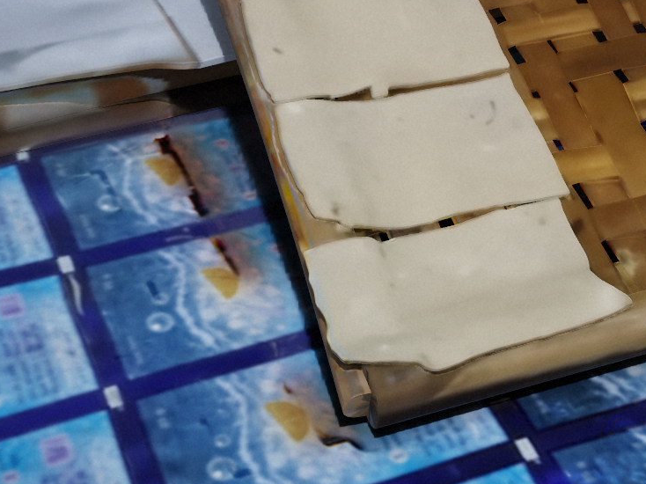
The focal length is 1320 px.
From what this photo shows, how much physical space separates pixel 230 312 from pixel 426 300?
83 millimetres

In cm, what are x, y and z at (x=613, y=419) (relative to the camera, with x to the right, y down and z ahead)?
(10.4, 6.3, 47.2)

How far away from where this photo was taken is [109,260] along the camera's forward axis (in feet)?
1.796

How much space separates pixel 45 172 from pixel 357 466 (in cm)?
22.3

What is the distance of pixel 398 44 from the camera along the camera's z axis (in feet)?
1.848

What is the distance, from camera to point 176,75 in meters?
0.619

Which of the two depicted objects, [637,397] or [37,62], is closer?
[637,397]

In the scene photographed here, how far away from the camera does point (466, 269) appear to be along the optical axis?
1.621 feet

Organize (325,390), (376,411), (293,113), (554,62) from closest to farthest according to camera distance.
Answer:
(376,411)
(325,390)
(293,113)
(554,62)

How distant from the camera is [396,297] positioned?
483mm

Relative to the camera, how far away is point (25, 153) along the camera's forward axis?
60.8 centimetres

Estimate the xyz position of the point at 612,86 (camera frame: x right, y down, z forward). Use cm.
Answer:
(12.3, -6.6, 56.0)

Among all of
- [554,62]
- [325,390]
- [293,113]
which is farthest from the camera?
[554,62]

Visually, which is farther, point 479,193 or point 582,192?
point 582,192

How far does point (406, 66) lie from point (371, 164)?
57 millimetres

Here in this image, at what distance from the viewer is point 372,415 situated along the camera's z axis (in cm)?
46.3

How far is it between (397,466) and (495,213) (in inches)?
4.40

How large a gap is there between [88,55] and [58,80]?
20 millimetres

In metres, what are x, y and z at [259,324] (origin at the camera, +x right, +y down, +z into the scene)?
(-0.025, 0.032, 0.515)

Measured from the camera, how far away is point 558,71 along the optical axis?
563mm

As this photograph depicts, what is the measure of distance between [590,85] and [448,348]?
0.159m

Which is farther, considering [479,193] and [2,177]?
[2,177]

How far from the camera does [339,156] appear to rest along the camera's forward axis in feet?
1.708
